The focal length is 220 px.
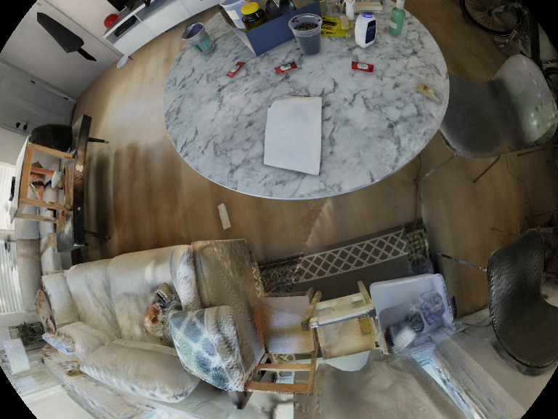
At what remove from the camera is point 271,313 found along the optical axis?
982mm

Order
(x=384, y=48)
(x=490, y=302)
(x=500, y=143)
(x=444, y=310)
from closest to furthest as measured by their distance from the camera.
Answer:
1. (x=384, y=48)
2. (x=490, y=302)
3. (x=500, y=143)
4. (x=444, y=310)

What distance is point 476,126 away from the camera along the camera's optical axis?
0.688m

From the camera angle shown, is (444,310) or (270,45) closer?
(270,45)

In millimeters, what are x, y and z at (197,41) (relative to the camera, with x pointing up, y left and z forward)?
(598, 292, 590)

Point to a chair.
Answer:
(504,271)

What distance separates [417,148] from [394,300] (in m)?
0.974

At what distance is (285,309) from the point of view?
3.180ft

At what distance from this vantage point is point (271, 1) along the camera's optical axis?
44.6cm

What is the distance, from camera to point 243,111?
0.602 m

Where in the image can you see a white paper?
(293, 145)

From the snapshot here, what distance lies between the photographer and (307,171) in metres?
0.529

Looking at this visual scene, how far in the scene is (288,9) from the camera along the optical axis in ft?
1.545

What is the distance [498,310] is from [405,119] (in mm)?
961

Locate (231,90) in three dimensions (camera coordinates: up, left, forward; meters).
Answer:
(0.380, 0.152, 0.624)

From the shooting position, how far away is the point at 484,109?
67.4 centimetres

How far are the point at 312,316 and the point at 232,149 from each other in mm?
688

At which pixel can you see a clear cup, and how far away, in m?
(312,43), 0.511 m

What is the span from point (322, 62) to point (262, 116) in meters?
0.259

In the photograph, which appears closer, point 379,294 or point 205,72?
point 205,72
